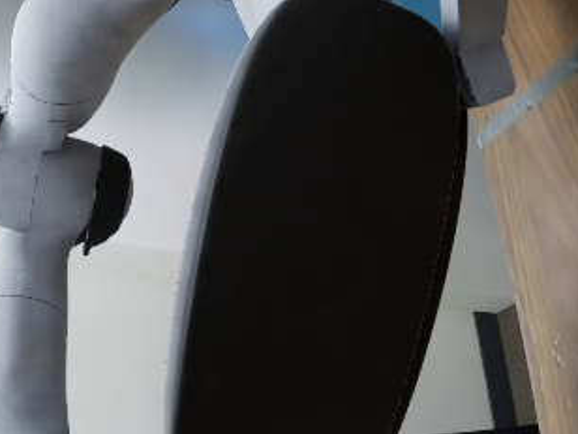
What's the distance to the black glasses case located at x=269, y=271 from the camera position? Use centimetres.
10.4 centimetres

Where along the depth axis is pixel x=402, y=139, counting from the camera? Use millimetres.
113 millimetres

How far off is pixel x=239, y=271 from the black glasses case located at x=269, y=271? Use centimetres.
0.7 centimetres

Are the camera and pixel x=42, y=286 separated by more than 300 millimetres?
Yes

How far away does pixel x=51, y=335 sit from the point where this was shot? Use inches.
17.6 inches

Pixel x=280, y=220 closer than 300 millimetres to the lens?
Yes

